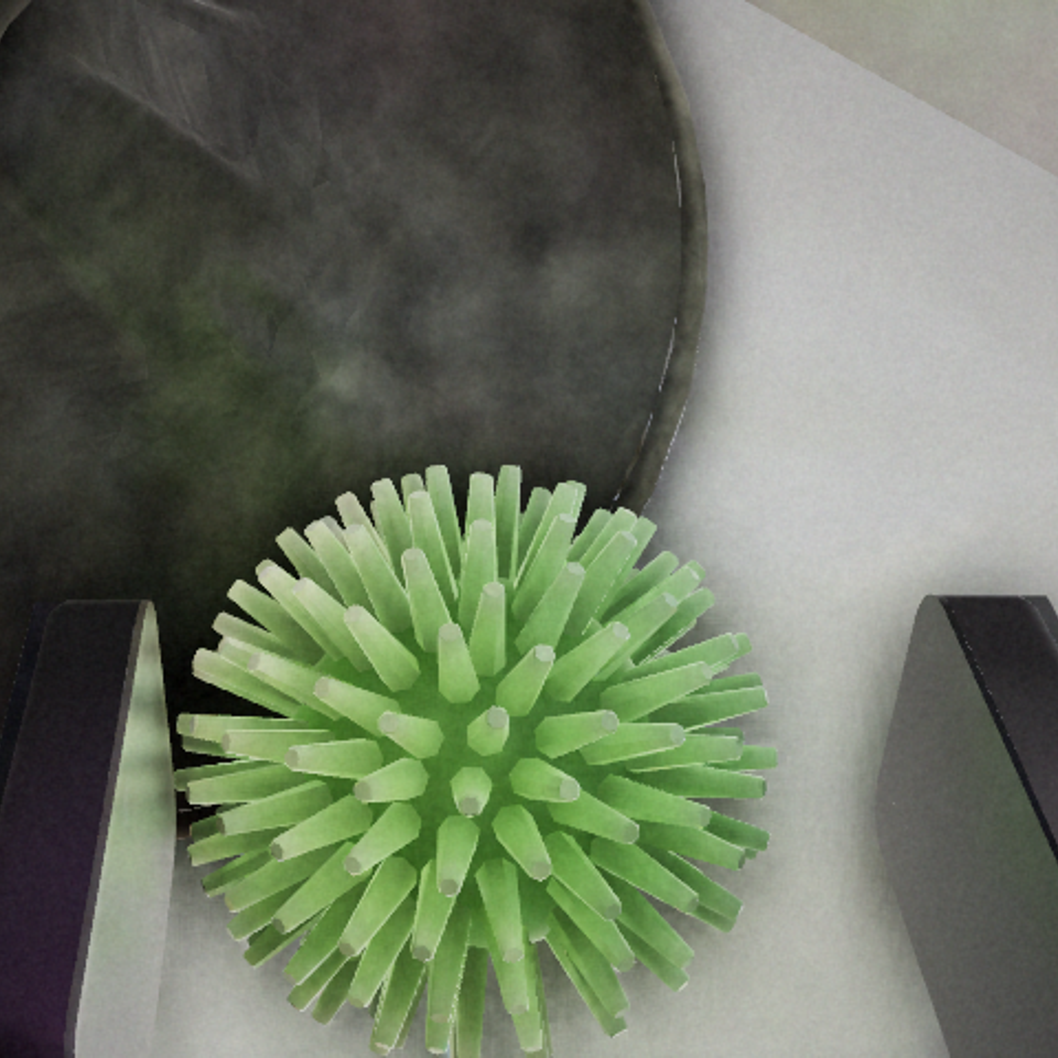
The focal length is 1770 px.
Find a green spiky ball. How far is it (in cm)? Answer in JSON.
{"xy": [488, 719], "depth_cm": 10.0}
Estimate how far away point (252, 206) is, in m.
0.118
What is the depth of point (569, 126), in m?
0.134
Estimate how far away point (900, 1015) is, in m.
0.133
